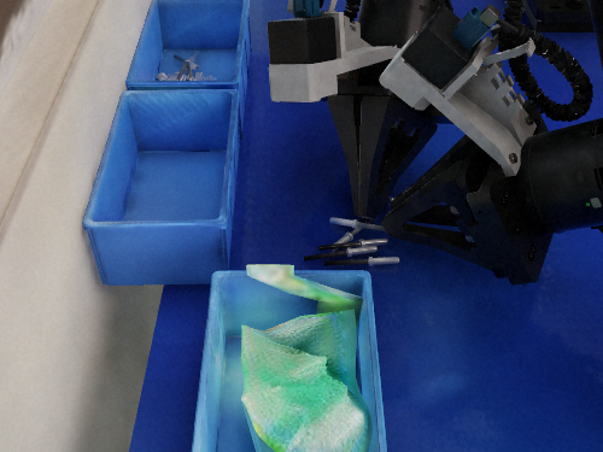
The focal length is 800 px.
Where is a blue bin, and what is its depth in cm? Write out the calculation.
Location: (164, 197)
Opposite edges: (92, 187), (236, 187)
Size in pixels = 236 - 92 = 144 px
Physical size ≈ 9.5 cm
Distance from the camera = focal length × physical size / size in pixels = 800 × 9.5 / 144 = 52.8 cm
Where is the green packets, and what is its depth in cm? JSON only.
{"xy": [302, 389], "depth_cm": 35.6}
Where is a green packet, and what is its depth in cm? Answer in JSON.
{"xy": [271, 277], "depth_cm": 40.7}
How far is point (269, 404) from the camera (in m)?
0.348
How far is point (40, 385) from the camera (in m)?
0.391
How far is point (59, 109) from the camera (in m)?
0.421
